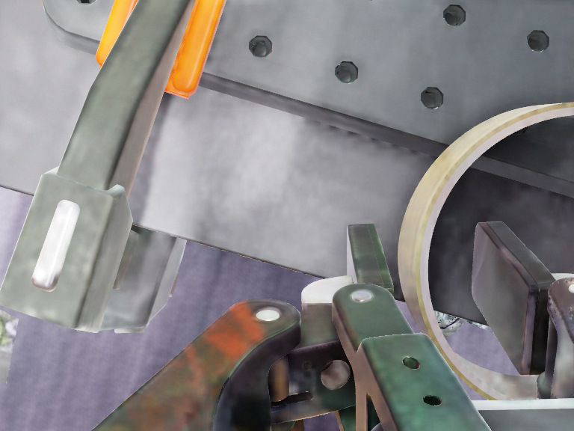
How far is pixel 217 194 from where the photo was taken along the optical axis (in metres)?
0.191

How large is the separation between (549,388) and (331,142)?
0.093m

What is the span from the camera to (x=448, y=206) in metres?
0.195

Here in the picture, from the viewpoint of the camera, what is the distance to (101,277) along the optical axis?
15.1 cm

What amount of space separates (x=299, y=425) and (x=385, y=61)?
107 millimetres

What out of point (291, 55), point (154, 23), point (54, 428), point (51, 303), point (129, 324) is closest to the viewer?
point (51, 303)

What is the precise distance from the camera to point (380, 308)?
120 mm

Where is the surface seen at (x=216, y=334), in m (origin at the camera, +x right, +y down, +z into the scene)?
(-0.012, 0.021, 0.114)

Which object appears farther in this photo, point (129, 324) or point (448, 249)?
point (129, 324)

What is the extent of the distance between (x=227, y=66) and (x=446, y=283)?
8.9cm

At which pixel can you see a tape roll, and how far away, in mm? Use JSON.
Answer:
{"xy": [415, 262], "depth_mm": 165}

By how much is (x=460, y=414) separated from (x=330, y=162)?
0.117m

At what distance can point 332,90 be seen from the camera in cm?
18.4

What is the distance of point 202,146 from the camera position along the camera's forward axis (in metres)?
0.192

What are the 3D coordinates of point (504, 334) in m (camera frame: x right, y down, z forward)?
(0.050, 0.027, 0.149)

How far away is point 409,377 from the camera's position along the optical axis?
0.093m

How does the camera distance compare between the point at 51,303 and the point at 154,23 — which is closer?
the point at 51,303

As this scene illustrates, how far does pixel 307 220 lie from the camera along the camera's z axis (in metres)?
0.192
